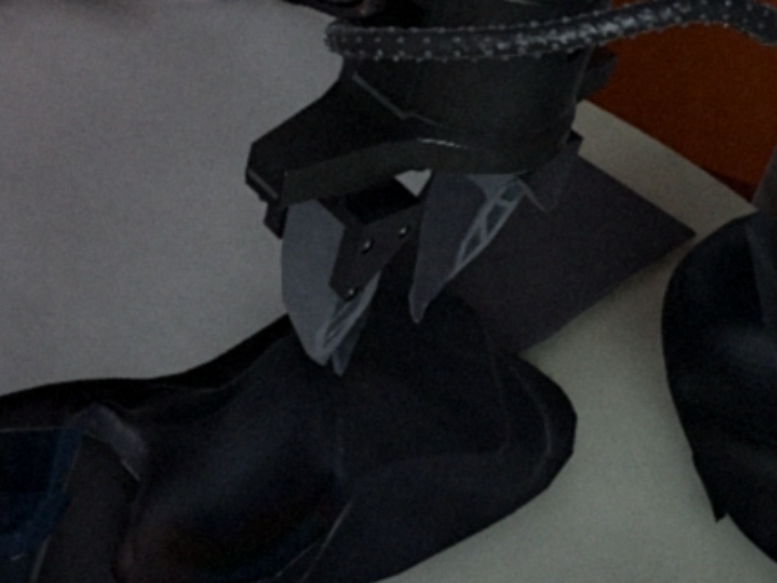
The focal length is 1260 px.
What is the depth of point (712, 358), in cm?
47.6
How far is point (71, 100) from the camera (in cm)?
60.2
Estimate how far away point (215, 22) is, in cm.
68.4
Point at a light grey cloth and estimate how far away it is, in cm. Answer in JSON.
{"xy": [109, 231], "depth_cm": 53.8}
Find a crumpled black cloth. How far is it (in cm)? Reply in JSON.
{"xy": [423, 478], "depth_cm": 45.0}
